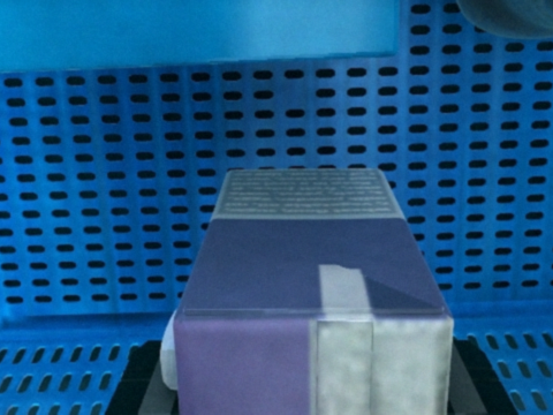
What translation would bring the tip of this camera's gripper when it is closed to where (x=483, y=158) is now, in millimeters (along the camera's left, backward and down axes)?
(-76, -136, -52)

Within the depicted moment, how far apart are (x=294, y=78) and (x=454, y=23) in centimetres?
6.4

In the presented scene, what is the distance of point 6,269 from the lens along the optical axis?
0.974 feet

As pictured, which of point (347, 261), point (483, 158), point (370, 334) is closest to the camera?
point (370, 334)

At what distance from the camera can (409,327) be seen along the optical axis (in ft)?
0.324

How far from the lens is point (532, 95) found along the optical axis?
269 millimetres

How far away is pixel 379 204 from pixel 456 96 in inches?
5.35

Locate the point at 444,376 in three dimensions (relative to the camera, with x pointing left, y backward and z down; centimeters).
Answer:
(-2.4, -10.1, 2.5)

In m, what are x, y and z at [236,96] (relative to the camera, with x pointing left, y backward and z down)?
(0.016, -0.275, -0.044)

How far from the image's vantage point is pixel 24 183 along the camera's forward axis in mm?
281

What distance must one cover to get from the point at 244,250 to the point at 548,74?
19.0 centimetres

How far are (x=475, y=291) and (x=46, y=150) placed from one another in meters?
0.184

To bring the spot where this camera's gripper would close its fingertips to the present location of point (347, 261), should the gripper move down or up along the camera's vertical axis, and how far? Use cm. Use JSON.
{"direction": "up", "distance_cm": 2.4}

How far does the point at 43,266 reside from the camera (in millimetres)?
296

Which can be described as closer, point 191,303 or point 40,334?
point 191,303

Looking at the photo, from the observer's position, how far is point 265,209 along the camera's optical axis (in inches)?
5.82

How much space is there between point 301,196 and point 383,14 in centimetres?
5.9

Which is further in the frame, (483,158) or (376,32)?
(483,158)

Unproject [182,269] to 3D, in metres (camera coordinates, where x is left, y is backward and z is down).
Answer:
(0.039, -0.290, 0.026)

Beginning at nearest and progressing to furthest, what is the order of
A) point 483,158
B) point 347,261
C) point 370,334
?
1. point 370,334
2. point 347,261
3. point 483,158

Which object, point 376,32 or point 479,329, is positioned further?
point 479,329

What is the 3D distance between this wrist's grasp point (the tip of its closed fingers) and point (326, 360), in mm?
42

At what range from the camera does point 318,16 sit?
0.106m

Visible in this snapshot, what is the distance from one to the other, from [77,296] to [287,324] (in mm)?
220

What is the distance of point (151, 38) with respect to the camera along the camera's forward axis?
0.351 ft

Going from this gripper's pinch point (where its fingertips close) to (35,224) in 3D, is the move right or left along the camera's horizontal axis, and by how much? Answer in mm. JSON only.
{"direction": "left", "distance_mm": 104}

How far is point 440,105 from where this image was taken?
270 millimetres
